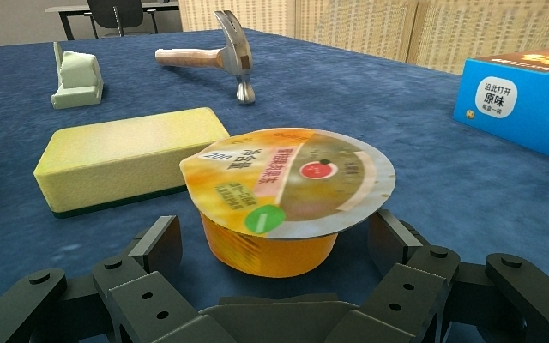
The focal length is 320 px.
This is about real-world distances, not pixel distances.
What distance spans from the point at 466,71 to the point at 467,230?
0.568 feet

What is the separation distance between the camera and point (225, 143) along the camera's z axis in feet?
0.583

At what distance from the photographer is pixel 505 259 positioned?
0.302ft

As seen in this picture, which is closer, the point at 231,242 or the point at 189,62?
the point at 231,242

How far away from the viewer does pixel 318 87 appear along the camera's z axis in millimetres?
410

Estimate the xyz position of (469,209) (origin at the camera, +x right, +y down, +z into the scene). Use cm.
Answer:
(11.2, 2.2, 18.2)

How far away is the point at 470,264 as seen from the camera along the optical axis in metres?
0.102

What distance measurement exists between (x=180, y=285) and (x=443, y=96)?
0.351 m

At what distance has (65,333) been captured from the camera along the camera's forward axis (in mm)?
92

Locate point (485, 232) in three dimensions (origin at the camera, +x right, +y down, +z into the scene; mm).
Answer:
(110, 32, 165)

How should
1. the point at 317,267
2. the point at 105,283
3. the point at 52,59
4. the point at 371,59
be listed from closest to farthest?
the point at 105,283
the point at 317,267
the point at 371,59
the point at 52,59

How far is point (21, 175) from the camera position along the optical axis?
0.762 feet

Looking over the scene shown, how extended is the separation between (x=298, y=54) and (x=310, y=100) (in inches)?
11.58

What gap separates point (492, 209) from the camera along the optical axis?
18.1 centimetres

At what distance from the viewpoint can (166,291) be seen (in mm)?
76

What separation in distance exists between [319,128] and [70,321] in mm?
240

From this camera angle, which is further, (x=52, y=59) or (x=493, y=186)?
(x=52, y=59)
